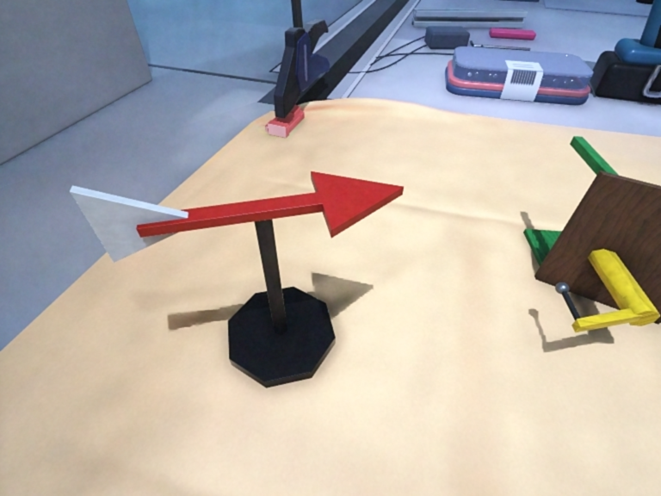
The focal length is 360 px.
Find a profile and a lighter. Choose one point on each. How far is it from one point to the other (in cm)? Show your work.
Profile: at (511, 18), depth ≈ 75.7 cm
Lighter: at (522, 34), depth ≈ 69.6 cm
Offset in the image plane ≈ 7.0 cm
Depth offset = 75.7 − 69.6 = 6.1 cm
Total distance = √(offset in the image plane² + depth offset²) = √(7.0² + 6.1²) = 9.3 cm
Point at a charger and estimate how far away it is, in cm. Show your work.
Pixel: (441, 40)
Edges: (424, 37), (469, 37)
Apparent size = 469 − 424 = 45 px
True size ≈ 7.9 cm
Distance = focal length × true size ÷ apparent size = 360 × 7.9 ÷ 45 = 63.2 cm
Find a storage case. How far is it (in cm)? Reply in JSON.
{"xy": [529, 76], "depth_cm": 47.2}
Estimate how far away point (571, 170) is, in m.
0.369
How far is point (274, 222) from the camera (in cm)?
30.5
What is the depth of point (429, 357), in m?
0.217
